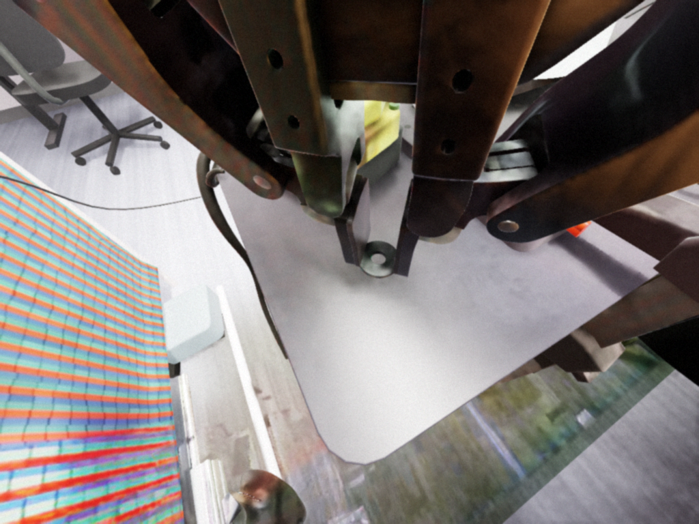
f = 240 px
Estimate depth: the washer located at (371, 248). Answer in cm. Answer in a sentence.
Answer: It's roughly 11.4 centimetres from the lens.
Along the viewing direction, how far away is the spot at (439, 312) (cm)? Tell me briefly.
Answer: Around 13.3 centimetres.
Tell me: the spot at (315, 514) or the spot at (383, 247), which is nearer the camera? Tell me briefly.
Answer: Should be the spot at (383, 247).
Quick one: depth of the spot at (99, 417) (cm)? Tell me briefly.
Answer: Looks like 53.3 centimetres.
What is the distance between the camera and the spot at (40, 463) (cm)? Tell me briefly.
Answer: Depth: 40.9 centimetres.
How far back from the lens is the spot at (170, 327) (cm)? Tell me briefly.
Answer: Estimated at 90.0 centimetres.
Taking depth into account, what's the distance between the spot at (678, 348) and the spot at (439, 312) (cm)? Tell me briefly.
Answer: About 125.6 centimetres.
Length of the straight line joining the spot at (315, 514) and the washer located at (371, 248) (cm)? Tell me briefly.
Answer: Just about 94.2 centimetres.
